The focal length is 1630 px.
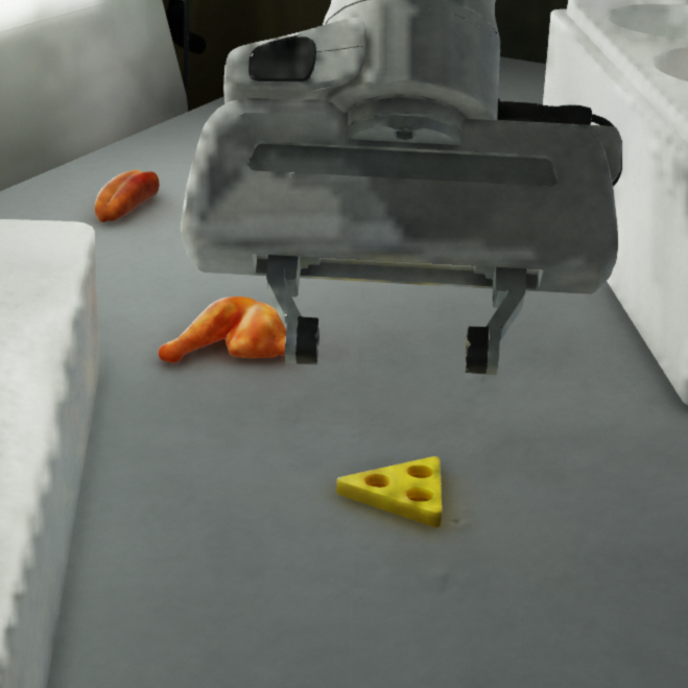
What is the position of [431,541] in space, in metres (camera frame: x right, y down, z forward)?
(0.038, 0.086, 0.711)

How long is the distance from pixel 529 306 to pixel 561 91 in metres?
0.216

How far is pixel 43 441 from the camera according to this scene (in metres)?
0.637

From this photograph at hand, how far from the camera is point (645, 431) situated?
32.05 inches

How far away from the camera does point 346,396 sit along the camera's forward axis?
2.752 feet

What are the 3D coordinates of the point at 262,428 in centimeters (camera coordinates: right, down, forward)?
(-4.0, 4.2, 80.2)

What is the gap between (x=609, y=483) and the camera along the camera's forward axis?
0.764 meters

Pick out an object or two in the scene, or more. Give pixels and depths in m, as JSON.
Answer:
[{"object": "yellow cheese wedge", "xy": [394, 485], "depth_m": 0.738}, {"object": "elongated reddish-brown toy food", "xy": [131, 189], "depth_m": 1.070}, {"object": "orange brown chicken leg", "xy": [241, 327], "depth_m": 0.876}]

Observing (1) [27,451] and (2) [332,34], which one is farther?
(2) [332,34]

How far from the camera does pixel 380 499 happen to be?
0.732 metres

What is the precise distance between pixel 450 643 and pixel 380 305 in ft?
1.118

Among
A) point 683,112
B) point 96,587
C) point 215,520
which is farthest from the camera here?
point 683,112

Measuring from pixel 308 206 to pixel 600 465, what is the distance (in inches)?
7.37

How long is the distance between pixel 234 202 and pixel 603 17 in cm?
42.4

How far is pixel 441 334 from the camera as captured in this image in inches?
36.02

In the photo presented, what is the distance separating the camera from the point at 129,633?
25.16 inches

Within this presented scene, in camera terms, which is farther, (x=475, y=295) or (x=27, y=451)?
(x=475, y=295)

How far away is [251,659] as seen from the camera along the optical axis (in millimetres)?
626
